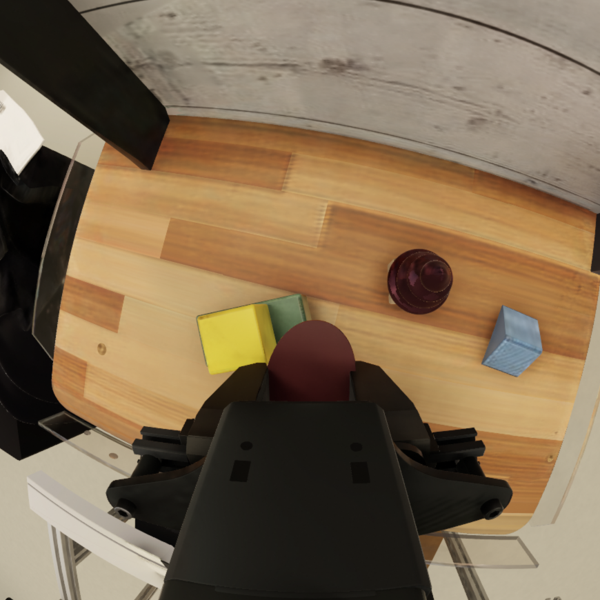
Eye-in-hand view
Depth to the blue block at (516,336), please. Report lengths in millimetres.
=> ~178 mm
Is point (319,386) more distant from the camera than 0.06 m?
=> Yep
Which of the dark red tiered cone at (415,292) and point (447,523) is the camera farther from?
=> The dark red tiered cone at (415,292)
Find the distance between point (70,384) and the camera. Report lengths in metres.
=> ~0.237 m
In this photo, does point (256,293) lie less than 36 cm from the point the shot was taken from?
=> Yep
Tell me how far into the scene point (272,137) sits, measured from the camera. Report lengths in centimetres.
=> ~21.8 cm
